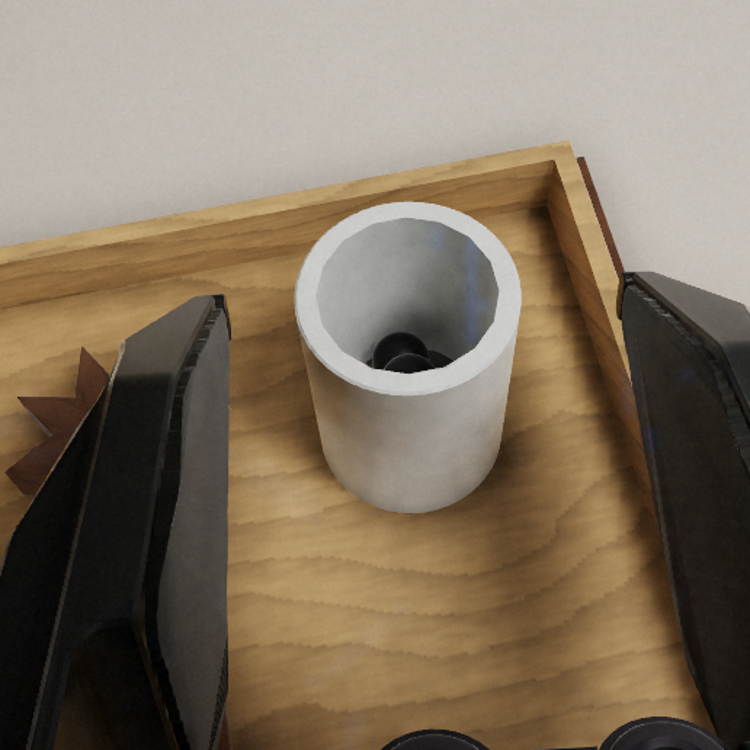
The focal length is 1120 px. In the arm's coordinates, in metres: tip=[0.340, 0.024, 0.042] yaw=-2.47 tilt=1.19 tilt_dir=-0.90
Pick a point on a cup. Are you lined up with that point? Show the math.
Cup: at (464, 308)
Spot straight below the gripper: (422, 357)
Gap right in the image ≈ 0.005 m
Gap up in the image ≈ 0.003 m
Image right, in the arm's axes = (cos(yaw), sin(yaw)) = (cos(-2.47), sin(-2.47)) = (-0.783, -0.622)
Image up, in the arm's axes = (-sin(yaw), cos(yaw)) = (0.622, -0.783)
Move = gap right × image right + gap up × image up = 0.005 × (-0.783, -0.622) + 0.003 × (0.622, -0.783) = (-0.002, -0.005) m
Target = tip + move = (0.340, 0.024) + (-0.002, -0.005) = (0.338, 0.019) m
Length of the move = √((-0.002)² + (-0.005)²) = 0.005 m
Lined up (within 0.02 m)? 0.005 < 0.02, so yes
